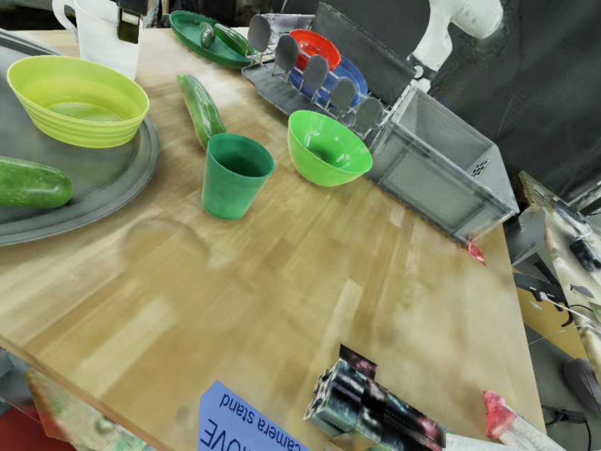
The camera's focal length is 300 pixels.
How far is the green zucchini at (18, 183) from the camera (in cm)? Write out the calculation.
True size ~ 4.0 cm
Edges: (17, 207), (21, 160)
Size in the image = sqrt((21 - 17)**2 + (207 - 160)**2) = 47 px
Depth = focal length * true size / size in the image = 300 * 4.0 / 47 = 25.5 cm
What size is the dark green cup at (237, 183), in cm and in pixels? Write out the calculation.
True size ~ 10.1 cm
Edges: (234, 219), (243, 136)
Size in the image = sqrt((243 - 234)**2 + (219 - 136)**2) = 83 px
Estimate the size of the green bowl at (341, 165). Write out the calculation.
True size ~ 13.4 cm
Edges: (288, 127), (360, 175)
Size in the image = sqrt((360 - 288)**2 + (175 - 127)**2) = 87 px
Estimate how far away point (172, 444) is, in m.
0.22
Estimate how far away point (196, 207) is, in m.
0.36
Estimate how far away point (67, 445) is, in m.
0.70
